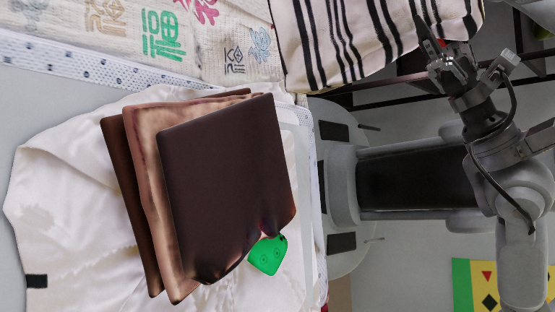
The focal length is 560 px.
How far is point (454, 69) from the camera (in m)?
0.737
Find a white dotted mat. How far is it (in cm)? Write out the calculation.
Location: (139, 79)
Edge pixels: (105, 85), (112, 59)
Apparent size = √((112 − 105)² + (85 − 59)²) = 27 px
True size ≈ 4.1 cm
Depth = focal length × true size ÷ apparent size = 560 × 4.1 ÷ 27 = 85.0 cm
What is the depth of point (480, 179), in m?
0.823
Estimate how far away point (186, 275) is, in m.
0.752
